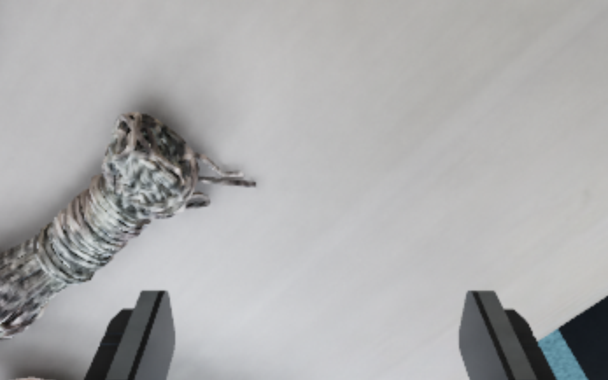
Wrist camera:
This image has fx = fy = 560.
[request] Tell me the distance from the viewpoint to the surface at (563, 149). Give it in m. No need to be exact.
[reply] 0.29 m
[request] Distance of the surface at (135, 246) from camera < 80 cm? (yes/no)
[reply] yes
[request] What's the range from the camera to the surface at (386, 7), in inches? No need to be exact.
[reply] 10 in
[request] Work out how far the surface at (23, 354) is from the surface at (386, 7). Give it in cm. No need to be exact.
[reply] 30 cm
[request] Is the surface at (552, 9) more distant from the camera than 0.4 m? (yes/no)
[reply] no
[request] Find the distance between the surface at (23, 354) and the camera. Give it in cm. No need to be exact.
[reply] 35 cm
